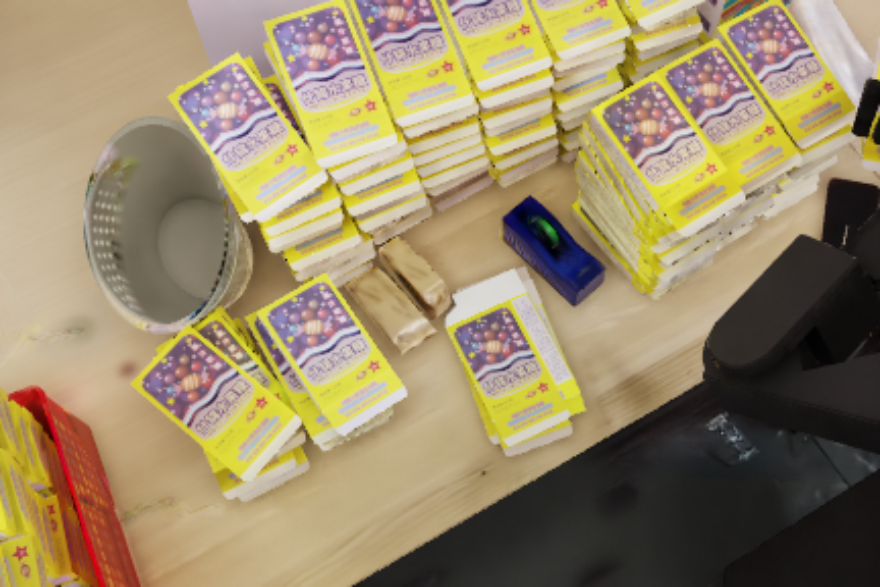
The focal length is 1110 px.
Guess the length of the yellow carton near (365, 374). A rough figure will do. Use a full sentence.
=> Tip to tip, the yellow carton near (365, 374) measures about 0.2 metres.
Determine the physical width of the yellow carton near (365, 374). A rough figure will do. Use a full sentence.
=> From the image, the width of the yellow carton near (365, 374) is estimated at 0.1 metres.
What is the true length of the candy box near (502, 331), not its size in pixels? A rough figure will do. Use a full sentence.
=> Measured along its longest side, the candy box near (502, 331) is about 0.2 metres.
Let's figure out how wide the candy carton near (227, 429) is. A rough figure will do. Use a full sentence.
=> The width of the candy carton near (227, 429) is 0.1 metres.
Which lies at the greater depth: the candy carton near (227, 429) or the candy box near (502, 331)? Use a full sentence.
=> As for the candy carton near (227, 429) and the candy box near (502, 331), the farther away is the candy box.
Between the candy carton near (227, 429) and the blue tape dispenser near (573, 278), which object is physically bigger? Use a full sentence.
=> Of the two objects, the blue tape dispenser near (573, 278) and the candy carton near (227, 429), the larger is the candy carton.
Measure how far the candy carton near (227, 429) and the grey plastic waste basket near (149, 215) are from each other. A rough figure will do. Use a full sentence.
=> The vector from the candy carton near (227, 429) to the grey plastic waste basket near (149, 215) has a length of 0.4 metres.
